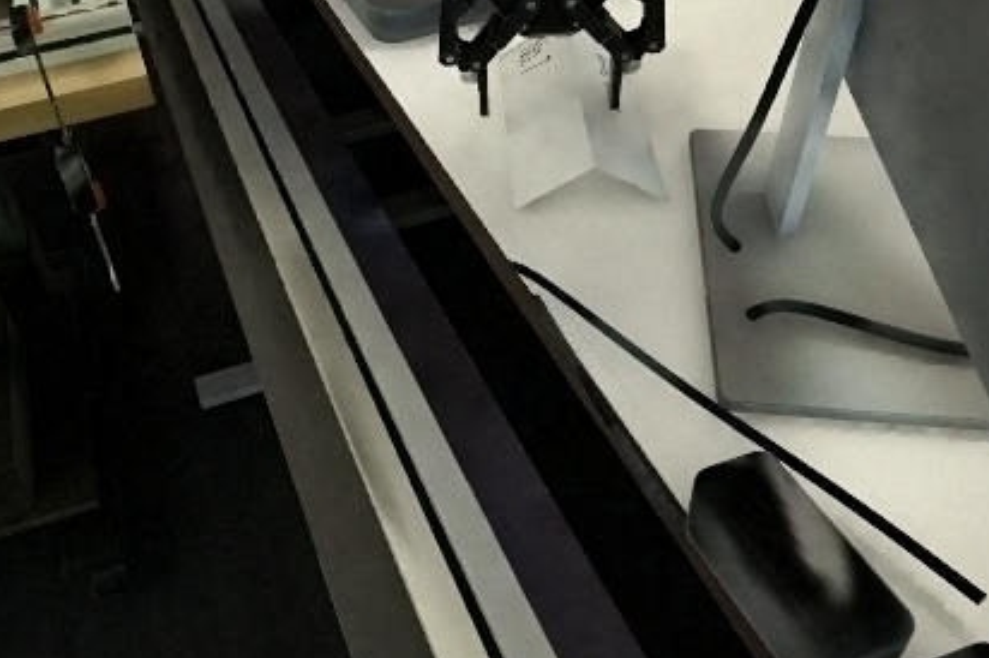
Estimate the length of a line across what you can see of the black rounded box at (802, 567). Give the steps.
Physical span ≈ 5.4 cm
Opposite edges: (741, 613), (844, 536)
Apparent span = √((844 - 741)² + (613 - 536)²) = 129 px
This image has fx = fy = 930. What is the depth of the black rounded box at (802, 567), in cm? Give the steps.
Depth = focal length · physical span / apparent span = 930 · 5.4 / 129 = 38.9 cm
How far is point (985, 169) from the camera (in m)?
0.341
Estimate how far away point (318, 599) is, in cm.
124.4
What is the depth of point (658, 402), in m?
0.487
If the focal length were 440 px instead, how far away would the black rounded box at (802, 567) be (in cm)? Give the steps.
Depth = focal length · physical span / apparent span = 440 · 5.4 / 129 = 18.4 cm
